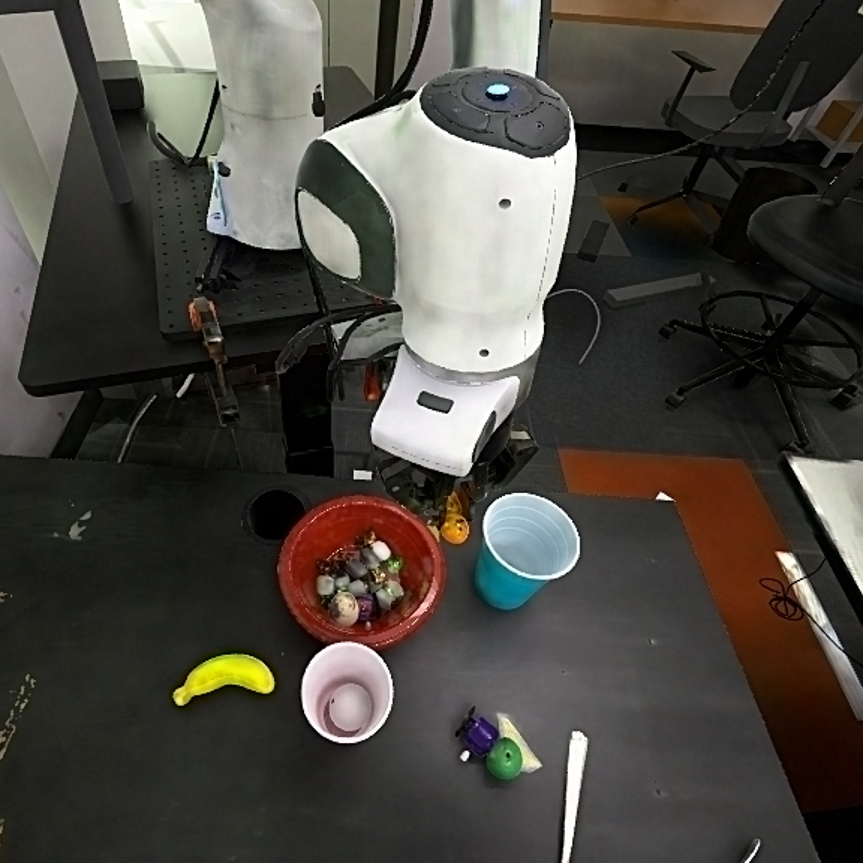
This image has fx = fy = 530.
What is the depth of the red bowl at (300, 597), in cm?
56.2
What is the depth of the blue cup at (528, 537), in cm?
59.7
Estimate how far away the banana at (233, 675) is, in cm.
50.5
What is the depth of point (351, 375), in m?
1.899
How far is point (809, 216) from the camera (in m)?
1.597
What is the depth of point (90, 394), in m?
1.684
